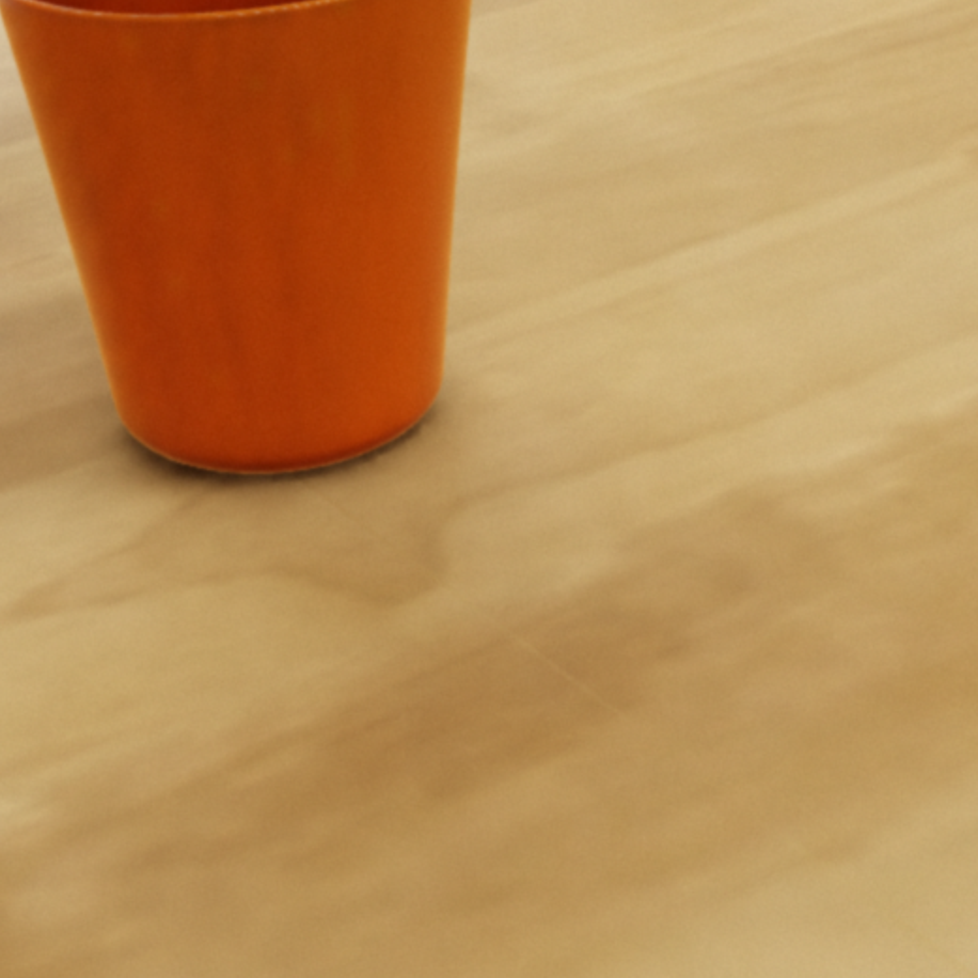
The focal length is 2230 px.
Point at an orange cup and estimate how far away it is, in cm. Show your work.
Position in the image: (316, 61)
Opposite edges: (60, 207), (456, 163)
Span in the image = √((456 - 60)² + (207 - 163)²) = 398 px
True span ≈ 6.4 cm
Distance = focal length · true span / span in the image = 2230 · 6.4 / 398 = 35.9 cm
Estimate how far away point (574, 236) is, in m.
0.45
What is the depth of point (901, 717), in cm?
29.3
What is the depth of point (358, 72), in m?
0.33
